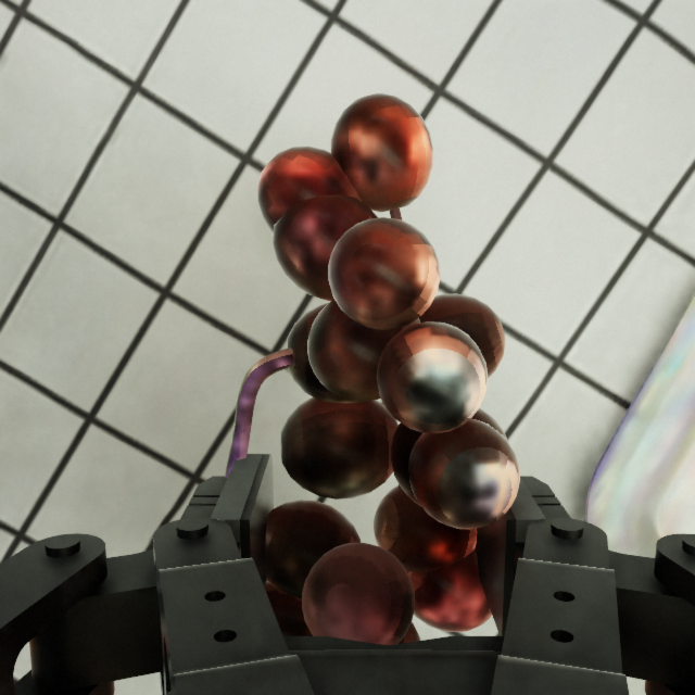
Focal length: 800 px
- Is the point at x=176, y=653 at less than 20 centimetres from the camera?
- Yes
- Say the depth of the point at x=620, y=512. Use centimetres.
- Around 25.1 centimetres
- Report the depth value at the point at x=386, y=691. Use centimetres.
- Around 8.7 centimetres
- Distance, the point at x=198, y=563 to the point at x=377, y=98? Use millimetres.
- Around 86 millimetres
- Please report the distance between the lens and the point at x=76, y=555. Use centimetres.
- Around 11.7 centimetres
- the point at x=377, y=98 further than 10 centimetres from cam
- Yes
